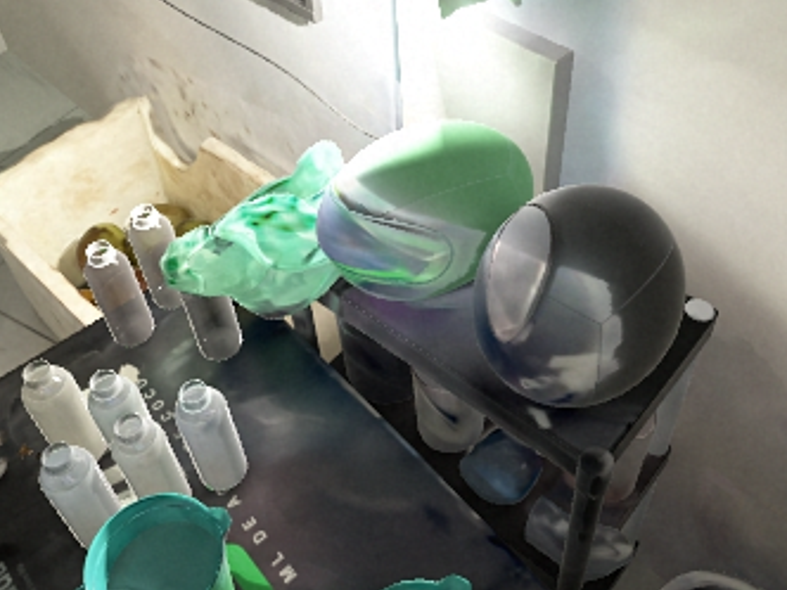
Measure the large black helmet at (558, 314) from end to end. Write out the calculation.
Actual size: about 26.3 cm
Endpoints: (498, 376), (658, 215)
Apparent size = sqrt((658 - 498)^2 + (376 - 215)^2) = 227 px
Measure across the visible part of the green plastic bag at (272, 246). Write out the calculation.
Actual size: about 17.5 cm
Endpoints: (241, 201), (310, 302)
Apparent size = sqrt((310 - 241)^2 + (302 - 201)^2) = 122 px
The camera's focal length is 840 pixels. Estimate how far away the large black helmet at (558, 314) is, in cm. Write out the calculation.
Depth = focal length * actual size / apparent size = 840 * 26.3 / 227 = 97.3 cm
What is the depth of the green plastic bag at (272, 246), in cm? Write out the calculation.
Depth = focal length * actual size / apparent size = 840 * 17.5 / 122 = 120.5 cm
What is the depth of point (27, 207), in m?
2.091
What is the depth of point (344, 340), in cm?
139.4
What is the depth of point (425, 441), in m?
1.422
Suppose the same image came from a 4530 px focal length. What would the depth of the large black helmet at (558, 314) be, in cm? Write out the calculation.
Depth = focal length * actual size / apparent size = 4530 * 26.3 / 227 = 524.8 cm
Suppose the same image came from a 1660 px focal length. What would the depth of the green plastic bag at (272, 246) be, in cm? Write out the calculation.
Depth = focal length * actual size / apparent size = 1660 * 17.5 / 122 = 238.1 cm
